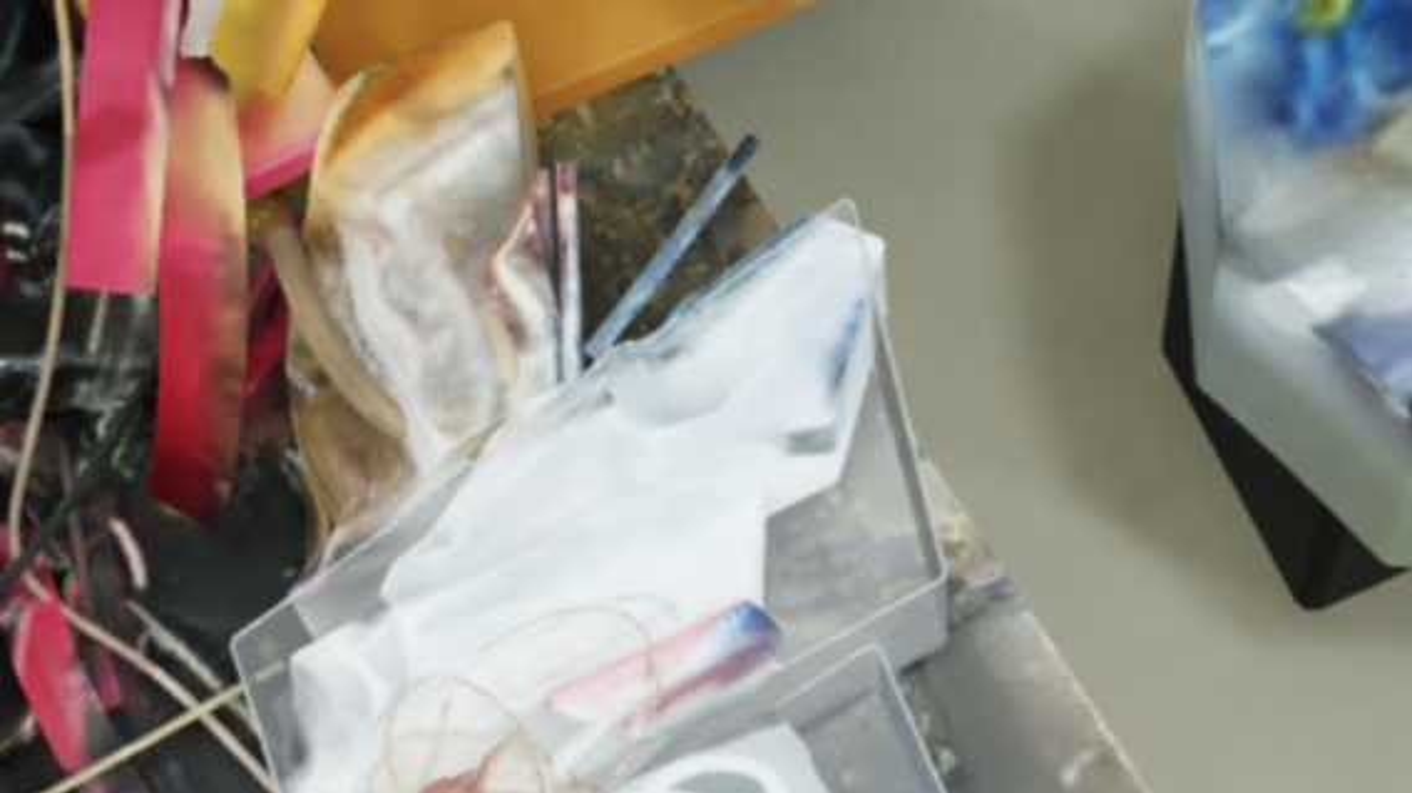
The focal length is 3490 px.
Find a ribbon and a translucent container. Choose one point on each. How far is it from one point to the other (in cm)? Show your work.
Ribbon: pixel (165, 167), depth ~ 107.8 cm
Translucent container: pixel (451, 274), depth ~ 108.5 cm
Offset across the image ~ 9.3 cm
Depth offset = 108.5 - 107.8 = 0.7 cm
Total distance = sqrt(offset across the image**2 + depth offset**2) = sqrt(9.3**2 + 0.7**2) = 9.3 cm
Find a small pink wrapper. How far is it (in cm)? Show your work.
Position in the image: (729, 650)
Edge pixels: (659, 694), (782, 635)
Span in pixels = sqrt((782 - 659)**2 + (694 - 635)**2) = 136 px
Physical span ~ 4.1 cm
Depth = focal length * physical span / span in pixels = 3490 * 4.1 / 136 = 105.2 cm
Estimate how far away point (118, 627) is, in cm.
112.7
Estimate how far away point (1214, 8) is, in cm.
130.4
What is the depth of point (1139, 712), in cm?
185.3
